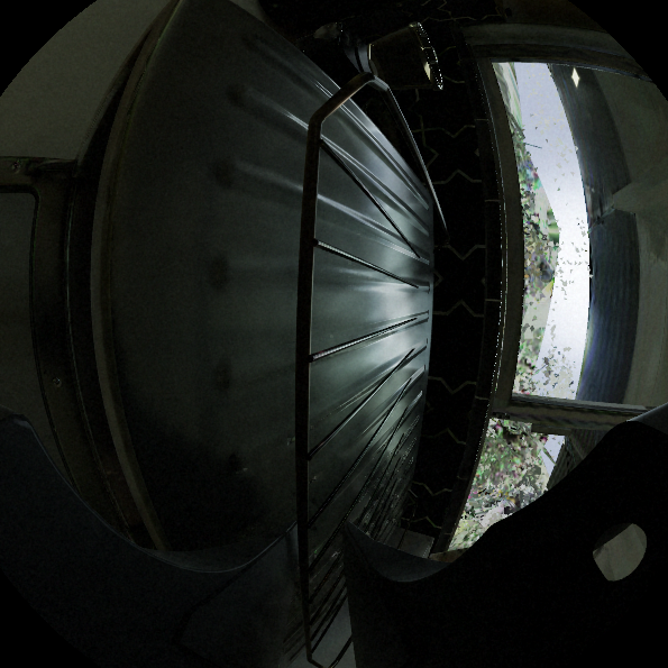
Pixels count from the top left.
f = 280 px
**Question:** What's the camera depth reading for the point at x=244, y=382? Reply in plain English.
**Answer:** Estimated at 79 mm.

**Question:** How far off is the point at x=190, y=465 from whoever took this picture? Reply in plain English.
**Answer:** Approximately 64 mm.

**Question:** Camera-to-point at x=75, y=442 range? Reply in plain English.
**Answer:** 148 mm or so.

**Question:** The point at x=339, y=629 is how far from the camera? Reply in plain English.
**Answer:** Looks like 208 mm.

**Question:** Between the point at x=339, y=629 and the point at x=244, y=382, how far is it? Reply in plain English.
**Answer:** It's about 374 mm.

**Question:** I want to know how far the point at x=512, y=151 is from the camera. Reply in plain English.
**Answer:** I'd estimate 356 mm.

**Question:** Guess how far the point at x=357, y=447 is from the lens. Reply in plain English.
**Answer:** 157 mm, roughly.

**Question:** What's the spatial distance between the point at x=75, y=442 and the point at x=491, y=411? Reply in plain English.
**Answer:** About 580 mm.

